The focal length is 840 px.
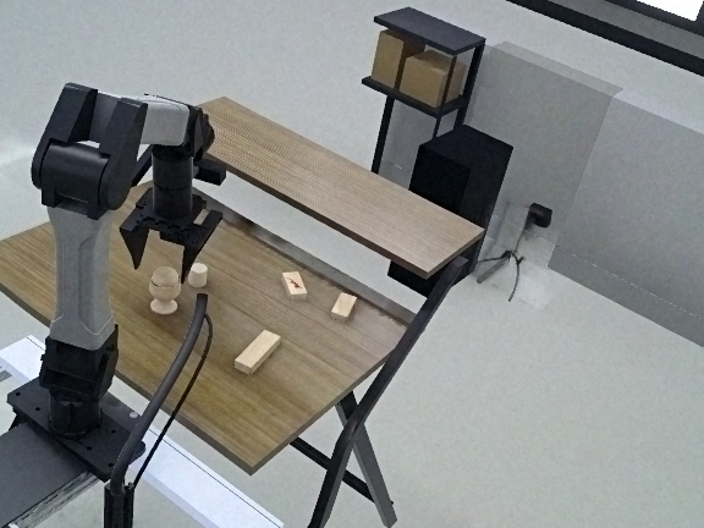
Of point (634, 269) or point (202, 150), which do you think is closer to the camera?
point (202, 150)

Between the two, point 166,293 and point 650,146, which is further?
point 650,146

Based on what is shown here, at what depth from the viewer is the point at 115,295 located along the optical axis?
4.488ft

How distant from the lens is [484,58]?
9.442ft

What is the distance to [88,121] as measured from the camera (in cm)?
95.4

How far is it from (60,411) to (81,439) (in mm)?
51

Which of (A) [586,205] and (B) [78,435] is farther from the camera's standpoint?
(A) [586,205]

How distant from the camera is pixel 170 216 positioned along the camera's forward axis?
49.05 inches

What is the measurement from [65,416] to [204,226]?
34.8 centimetres

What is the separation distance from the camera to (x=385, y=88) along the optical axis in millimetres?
2840

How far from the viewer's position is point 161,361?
4.141ft

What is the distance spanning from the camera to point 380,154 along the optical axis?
321.2cm

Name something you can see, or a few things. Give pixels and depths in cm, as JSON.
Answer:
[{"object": "long light wooden block", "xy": [256, 351], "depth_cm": 129.4}]

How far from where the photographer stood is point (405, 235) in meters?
1.421

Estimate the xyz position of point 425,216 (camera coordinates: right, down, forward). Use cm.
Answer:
(13.2, -8.4, 148.4)

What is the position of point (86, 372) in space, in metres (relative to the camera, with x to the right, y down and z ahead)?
(-0.333, 0.135, 1.057)

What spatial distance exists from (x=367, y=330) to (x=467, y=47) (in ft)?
5.107

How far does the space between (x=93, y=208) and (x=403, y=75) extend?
6.611 feet
